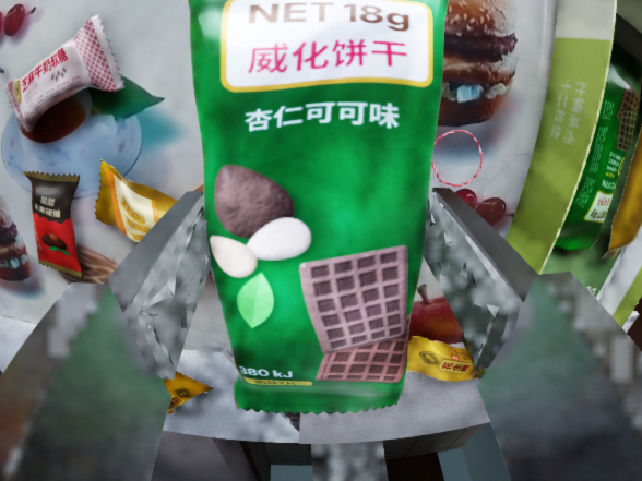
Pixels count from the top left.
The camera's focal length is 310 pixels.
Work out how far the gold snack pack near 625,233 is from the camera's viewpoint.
14.2cm.
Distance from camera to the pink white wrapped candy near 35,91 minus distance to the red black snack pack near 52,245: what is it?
-5.1cm.
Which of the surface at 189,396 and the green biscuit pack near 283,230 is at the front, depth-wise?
The green biscuit pack near 283,230.
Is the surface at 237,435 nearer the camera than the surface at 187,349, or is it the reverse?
The surface at 187,349.
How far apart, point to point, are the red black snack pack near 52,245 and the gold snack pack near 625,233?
37.0cm.
